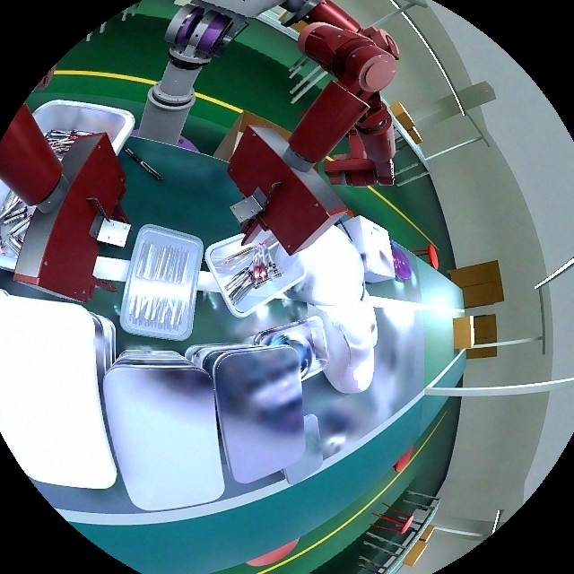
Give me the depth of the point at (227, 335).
About 436 millimeters.
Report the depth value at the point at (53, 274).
About 110 millimeters.
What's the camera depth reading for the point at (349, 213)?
About 1365 millimeters.
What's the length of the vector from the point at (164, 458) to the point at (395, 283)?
About 1037 millimeters.
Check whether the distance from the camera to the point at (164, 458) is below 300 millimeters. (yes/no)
Yes.
